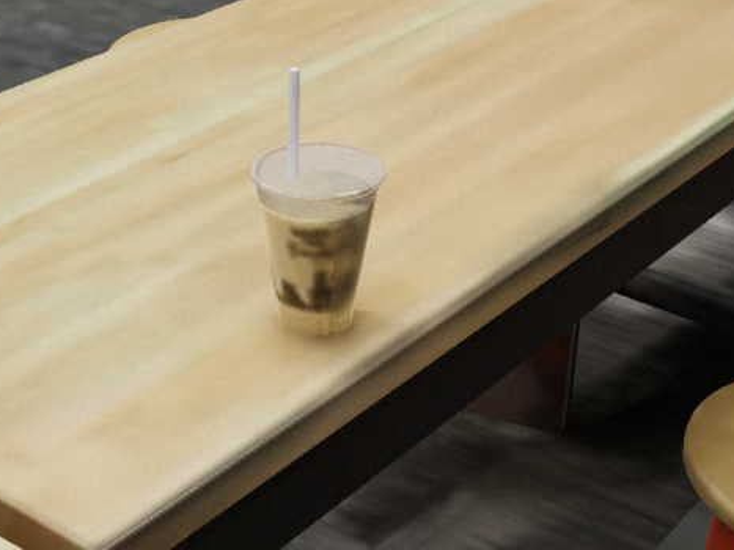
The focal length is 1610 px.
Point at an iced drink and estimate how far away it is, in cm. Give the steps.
Position in the image: (338, 186)
Opposite edges: (258, 192), (370, 218)
Size in the image = √((370 - 258)² + (218 - 192)²) = 115 px
Real size ≈ 8.5 cm
Depth = focal length · real size / size in the image = 1610 · 8.5 / 115 = 119.0 cm
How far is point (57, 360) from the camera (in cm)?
119.2
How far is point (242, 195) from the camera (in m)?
1.441
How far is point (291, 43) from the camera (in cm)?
178.3
